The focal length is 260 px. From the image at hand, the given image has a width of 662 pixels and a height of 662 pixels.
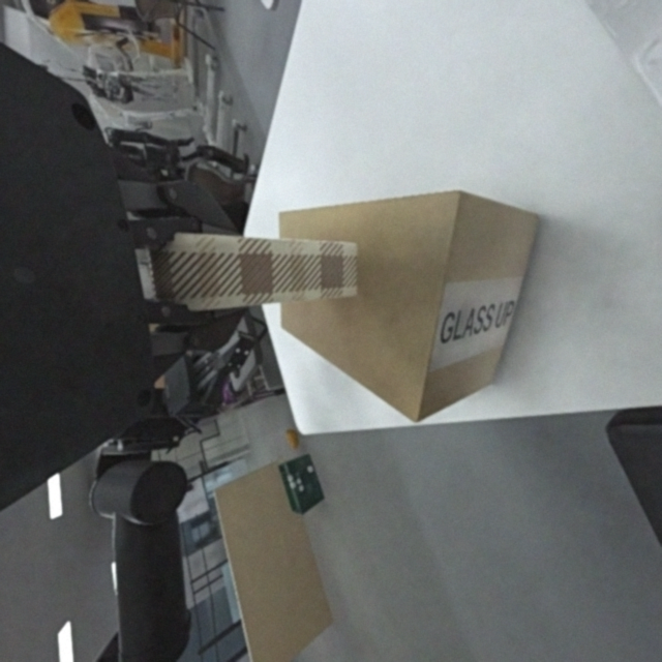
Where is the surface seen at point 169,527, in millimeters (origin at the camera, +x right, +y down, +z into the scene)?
(-225, 272, 361)

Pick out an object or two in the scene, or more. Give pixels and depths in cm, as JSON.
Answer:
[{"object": "beige plaid box", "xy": [204, 267], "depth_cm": 10.9}, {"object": "brown cardboard carton", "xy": [415, 252], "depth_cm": 15.3}]

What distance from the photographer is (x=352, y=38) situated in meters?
0.304

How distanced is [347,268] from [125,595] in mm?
485

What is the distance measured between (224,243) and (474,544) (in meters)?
1.705

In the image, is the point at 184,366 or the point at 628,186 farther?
the point at 184,366

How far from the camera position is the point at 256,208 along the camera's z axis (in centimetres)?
66.2

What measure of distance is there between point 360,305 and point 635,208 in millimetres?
167

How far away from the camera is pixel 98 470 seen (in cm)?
38.9

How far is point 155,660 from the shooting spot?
316 mm

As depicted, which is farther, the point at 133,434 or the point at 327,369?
the point at 327,369

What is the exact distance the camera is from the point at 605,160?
0.507 ft

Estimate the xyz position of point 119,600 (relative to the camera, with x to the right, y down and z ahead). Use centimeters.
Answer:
(-26.6, 33.9, 32.7)

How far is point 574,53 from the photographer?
0.518 feet

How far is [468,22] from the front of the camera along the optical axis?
203 mm

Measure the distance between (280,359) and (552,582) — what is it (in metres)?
1.329

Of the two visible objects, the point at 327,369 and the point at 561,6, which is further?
the point at 327,369

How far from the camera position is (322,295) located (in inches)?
5.67
